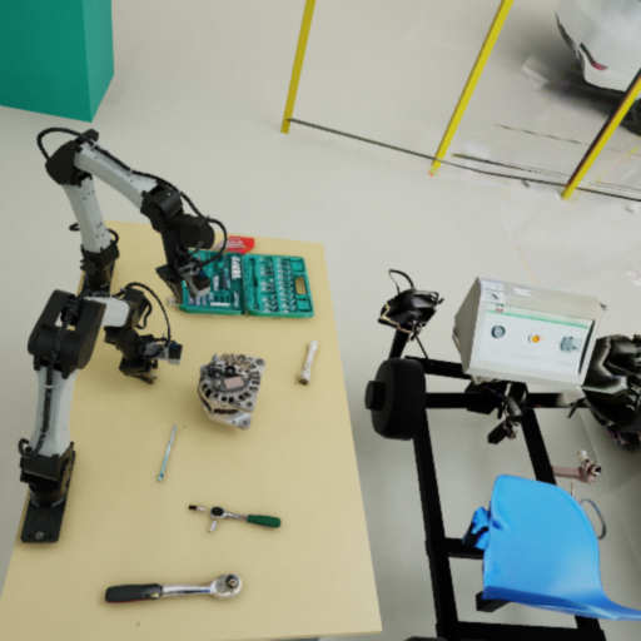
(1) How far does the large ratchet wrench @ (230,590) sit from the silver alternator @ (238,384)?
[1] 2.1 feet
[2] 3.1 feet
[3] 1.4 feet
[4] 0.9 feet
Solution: 3
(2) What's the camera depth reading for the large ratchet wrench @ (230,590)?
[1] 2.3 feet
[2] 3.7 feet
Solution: 2
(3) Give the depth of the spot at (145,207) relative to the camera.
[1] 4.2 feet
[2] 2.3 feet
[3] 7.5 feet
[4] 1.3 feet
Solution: 1
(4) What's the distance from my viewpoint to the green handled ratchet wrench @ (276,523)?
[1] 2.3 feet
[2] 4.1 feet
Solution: 2
